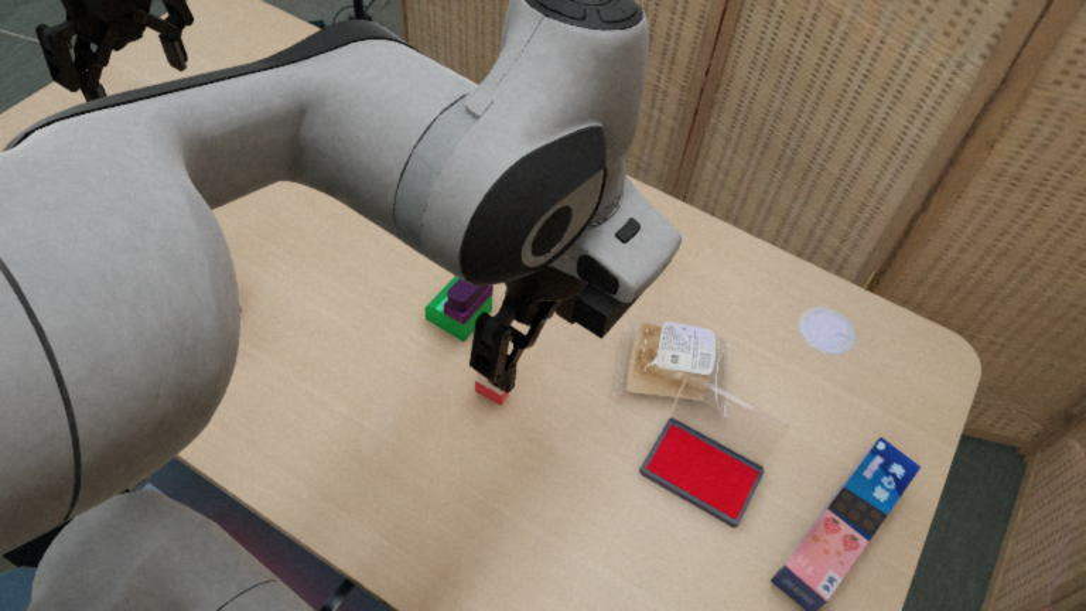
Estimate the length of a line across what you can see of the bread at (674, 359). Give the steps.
Actual size ≈ 14.5 cm
Endpoints: (619, 359), (731, 359)
Size in the image = 731 - 619 = 112 px
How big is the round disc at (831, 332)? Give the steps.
Actual size ≈ 7.6 cm
Endpoints: (800, 317), (853, 343)
Size in the image = √((853 - 800)² + (343 - 317)²) = 59 px
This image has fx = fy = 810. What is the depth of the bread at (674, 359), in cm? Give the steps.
Distance = focal length · actual size / size in the image = 810 · 14.5 / 112 = 104.9 cm
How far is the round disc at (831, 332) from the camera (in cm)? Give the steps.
Distance = focal length · actual size / size in the image = 810 · 7.6 / 59 = 104.3 cm
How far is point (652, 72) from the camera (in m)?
1.723
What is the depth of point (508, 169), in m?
0.393
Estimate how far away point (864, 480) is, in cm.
90.5
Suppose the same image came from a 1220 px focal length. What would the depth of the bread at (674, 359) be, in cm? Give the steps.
Distance = focal length · actual size / size in the image = 1220 · 14.5 / 112 = 157.9 cm
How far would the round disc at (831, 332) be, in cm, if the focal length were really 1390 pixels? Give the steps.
Distance = focal length · actual size / size in the image = 1390 · 7.6 / 59 = 179.1 cm
